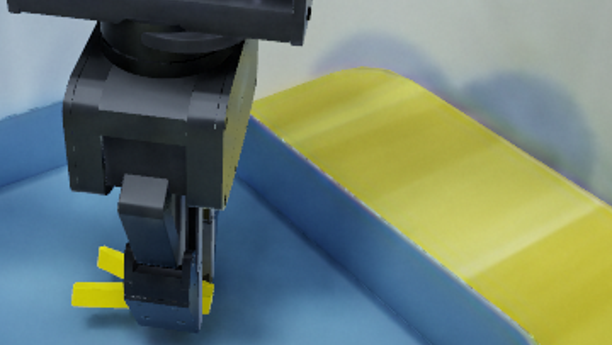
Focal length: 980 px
The z-distance from the camera to the surface at column 402, row 271 is 17.1 inches.
The z-distance from the camera to the yellow plastic clip at column 111, row 294 is 16.0 inches.
The surface at column 67, row 102 appears at a camera distance of 12.2 inches.
The segment joining the yellow plastic clip at column 111, row 294 and the surface at column 402, row 271 has a length of 5.0 inches.
Taking depth into account, the surface at column 136, row 50 and the surface at column 240, row 204 are 7.7 inches apart.
From the lens, the surface at column 240, row 204 is about 19.6 inches away.
In this image, the depth of the surface at column 192, row 123 is roughly 12.2 inches.
